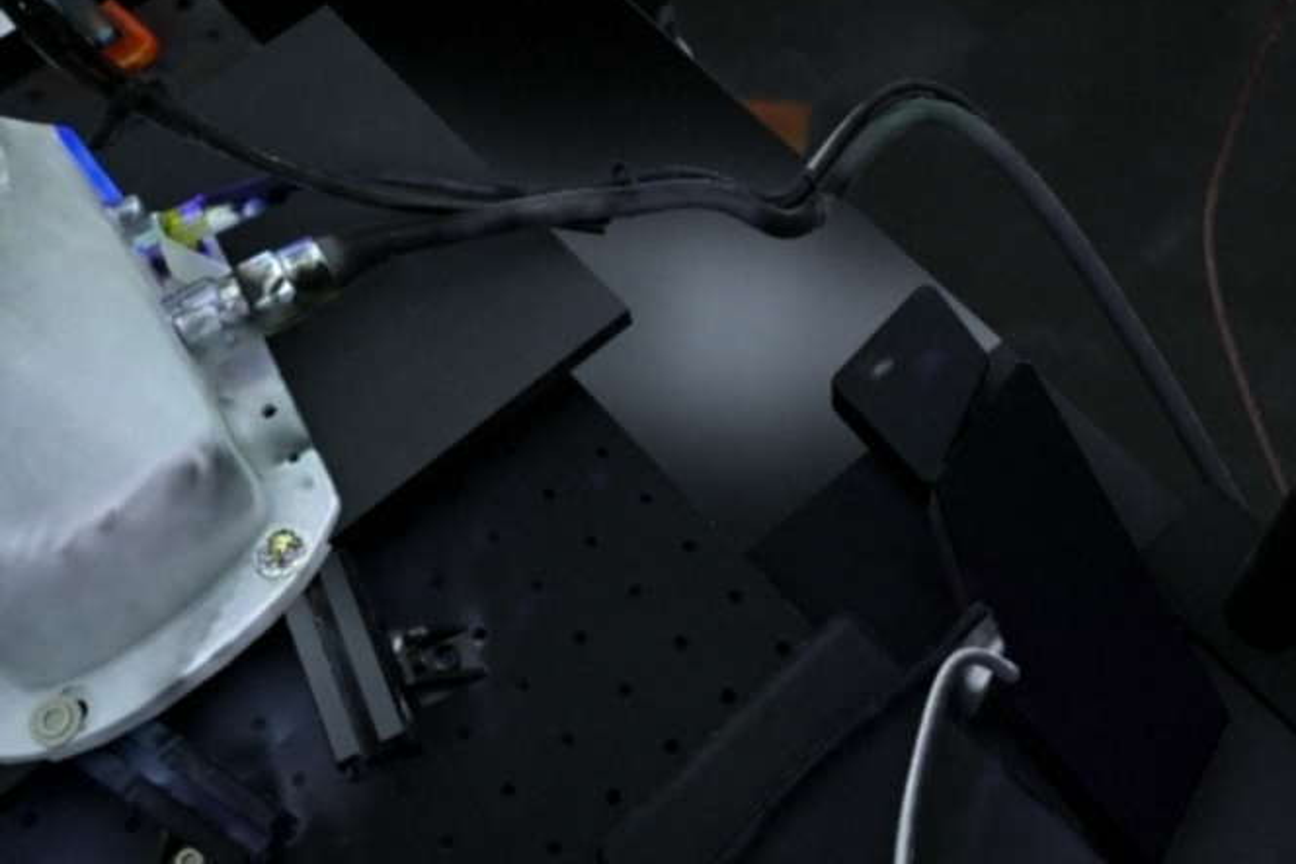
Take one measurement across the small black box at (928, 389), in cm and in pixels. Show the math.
Physical size ≈ 5.8 cm
Opposite edges: (868, 450), (977, 341)
Apparent size = √((977 − 868)² + (450 − 341)²) = 154 px
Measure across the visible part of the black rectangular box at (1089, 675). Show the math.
Physical size ≈ 14.7 cm
Opposite edges: (959, 445), (1177, 830)
Apparent size = √((1177 − 959)² + (830 − 445)²) = 442 px
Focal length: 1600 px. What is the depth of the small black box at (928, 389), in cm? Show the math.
Distance from the camera = focal length × physical size / apparent size = 1600 × 5.8 / 154 = 60.3 cm
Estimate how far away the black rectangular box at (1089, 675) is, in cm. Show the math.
Distance from the camera = focal length × physical size / apparent size = 1600 × 14.7 / 442 = 53.2 cm
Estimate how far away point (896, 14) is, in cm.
165.9
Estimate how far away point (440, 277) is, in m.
0.60
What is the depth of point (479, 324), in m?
0.59
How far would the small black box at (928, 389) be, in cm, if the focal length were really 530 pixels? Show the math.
Distance from the camera = focal length × physical size / apparent size = 530 × 5.8 / 154 = 20.0 cm
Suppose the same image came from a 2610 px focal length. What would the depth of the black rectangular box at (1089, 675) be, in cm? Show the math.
Distance from the camera = focal length × physical size / apparent size = 2610 × 14.7 / 442 = 86.8 cm
